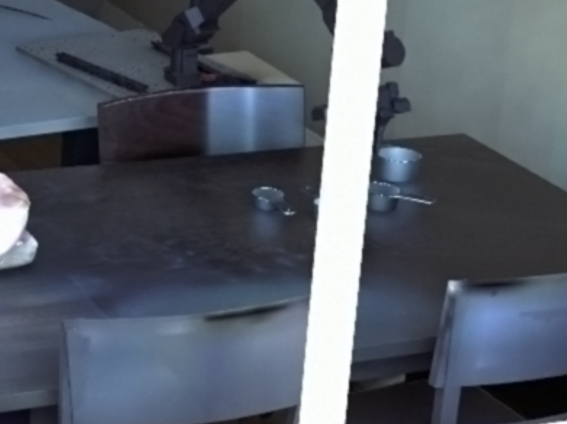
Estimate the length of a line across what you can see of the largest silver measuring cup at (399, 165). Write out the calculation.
Actual span: about 8.4 cm
Endpoints: (376, 158), (418, 171)
Span in pixels = sqrt((418 - 376)^2 + (171 - 158)^2) = 44 px
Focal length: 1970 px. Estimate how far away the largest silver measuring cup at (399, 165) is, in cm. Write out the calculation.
Distance = focal length * actual span / span in pixels = 1970 * 8.4 / 44 = 376.1 cm
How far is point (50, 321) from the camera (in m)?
3.040
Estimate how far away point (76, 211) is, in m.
3.512
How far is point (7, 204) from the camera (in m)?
3.185
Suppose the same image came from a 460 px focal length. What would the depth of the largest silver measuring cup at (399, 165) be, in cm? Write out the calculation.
Distance = focal length * actual span / span in pixels = 460 * 8.4 / 44 = 87.8 cm
